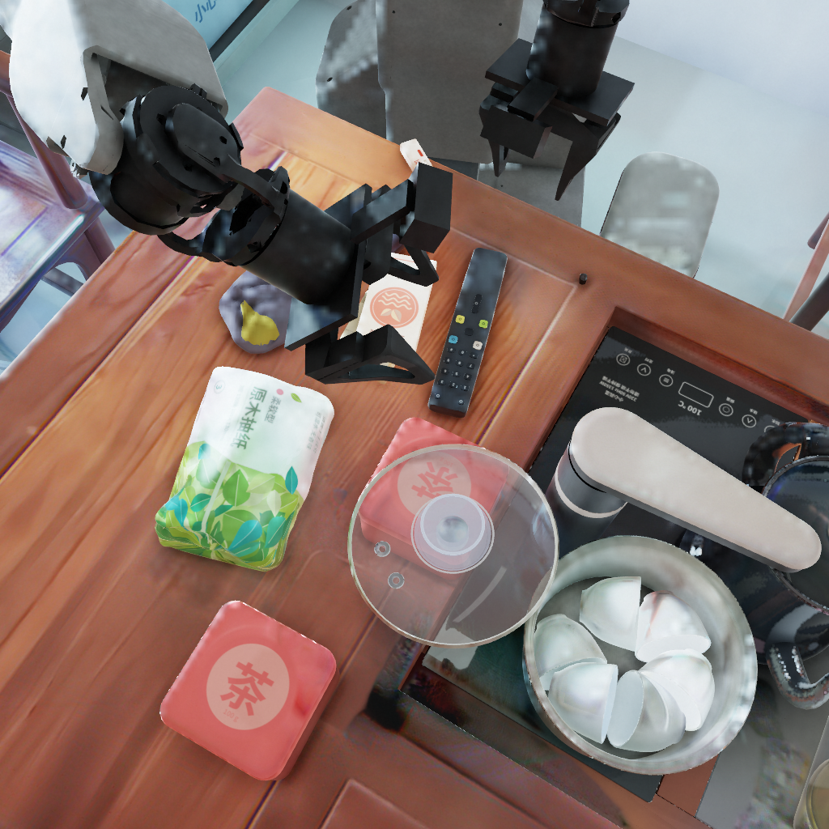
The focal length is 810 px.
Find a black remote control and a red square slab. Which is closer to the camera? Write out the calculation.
Black remote control: at (466, 313), depth ≈ 75.3 cm
Red square slab: at (229, 686), depth ≈ 55.9 cm
Depths: 55.9 < 75.3
Answer: red square slab
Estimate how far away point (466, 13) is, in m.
1.01
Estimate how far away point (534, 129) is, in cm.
56.0
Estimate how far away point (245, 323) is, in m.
0.74
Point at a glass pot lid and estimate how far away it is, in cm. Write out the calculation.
Position in the image: (431, 519)
Opposite edges: (347, 546), (559, 546)
Apparent size = 559 - 347 = 212 px
True size ≈ 15.6 cm
Depth = focal length × true size / apparent size = 810 × 15.6 / 212 = 59.6 cm
